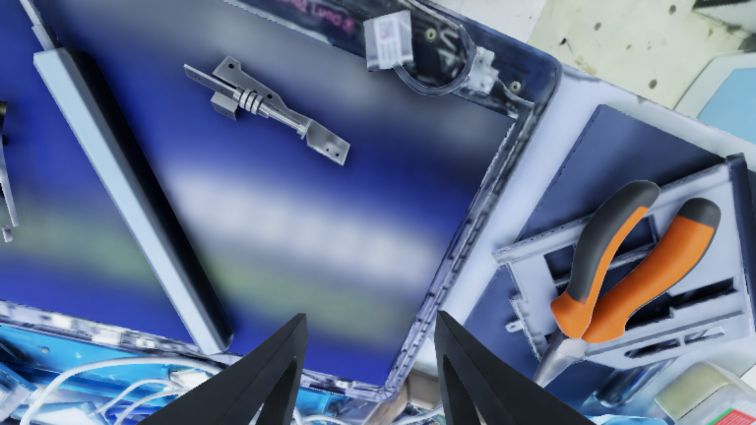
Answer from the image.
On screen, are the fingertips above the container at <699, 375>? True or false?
True.
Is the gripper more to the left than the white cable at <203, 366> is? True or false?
False.
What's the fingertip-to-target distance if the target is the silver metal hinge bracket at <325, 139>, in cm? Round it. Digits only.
9
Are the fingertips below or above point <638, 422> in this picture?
Above.
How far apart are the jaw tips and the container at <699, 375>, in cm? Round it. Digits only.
30
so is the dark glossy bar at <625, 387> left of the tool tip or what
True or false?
False.
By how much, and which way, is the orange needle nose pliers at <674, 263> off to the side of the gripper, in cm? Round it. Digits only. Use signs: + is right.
16
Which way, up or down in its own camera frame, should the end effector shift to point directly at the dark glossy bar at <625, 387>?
down
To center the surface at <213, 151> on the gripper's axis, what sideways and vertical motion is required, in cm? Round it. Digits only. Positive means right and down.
(-9, -5)
